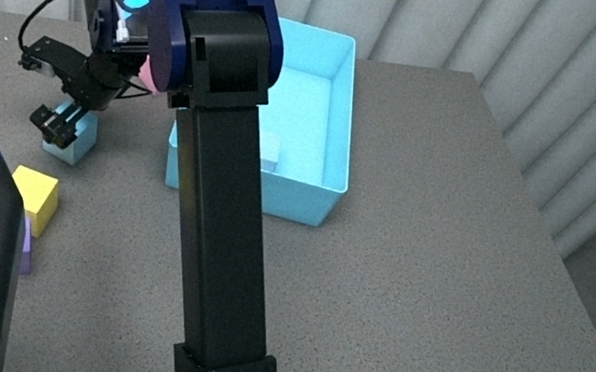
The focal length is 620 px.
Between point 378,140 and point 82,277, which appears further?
point 378,140

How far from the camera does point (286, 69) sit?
3.620 ft

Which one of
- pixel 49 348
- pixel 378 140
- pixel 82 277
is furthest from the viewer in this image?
pixel 378 140

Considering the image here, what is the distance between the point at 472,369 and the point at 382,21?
605mm

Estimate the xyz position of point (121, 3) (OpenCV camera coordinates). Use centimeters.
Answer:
(-15.8, -16.5, 53.0)

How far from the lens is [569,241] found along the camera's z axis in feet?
6.236

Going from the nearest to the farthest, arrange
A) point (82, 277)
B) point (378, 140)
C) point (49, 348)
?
point (49, 348) → point (82, 277) → point (378, 140)

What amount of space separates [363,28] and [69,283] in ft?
2.295

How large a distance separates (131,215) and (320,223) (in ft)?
0.882

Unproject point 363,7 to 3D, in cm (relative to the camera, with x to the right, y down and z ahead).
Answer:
(11.4, -31.7, 110.8)

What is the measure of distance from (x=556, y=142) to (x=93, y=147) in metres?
1.114

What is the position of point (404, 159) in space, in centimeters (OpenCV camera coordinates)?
(16.9, -4.6, 105.6)

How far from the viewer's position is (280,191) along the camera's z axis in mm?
852

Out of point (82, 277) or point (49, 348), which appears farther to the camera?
point (82, 277)

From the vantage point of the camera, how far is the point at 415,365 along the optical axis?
0.833 m

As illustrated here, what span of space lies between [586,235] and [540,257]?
95.8cm

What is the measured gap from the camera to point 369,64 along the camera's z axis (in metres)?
1.186

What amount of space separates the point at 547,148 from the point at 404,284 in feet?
2.550

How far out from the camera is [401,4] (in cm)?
115.5

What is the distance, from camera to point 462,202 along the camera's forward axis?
1.034 meters

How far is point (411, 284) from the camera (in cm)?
90.7

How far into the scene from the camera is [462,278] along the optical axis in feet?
3.085
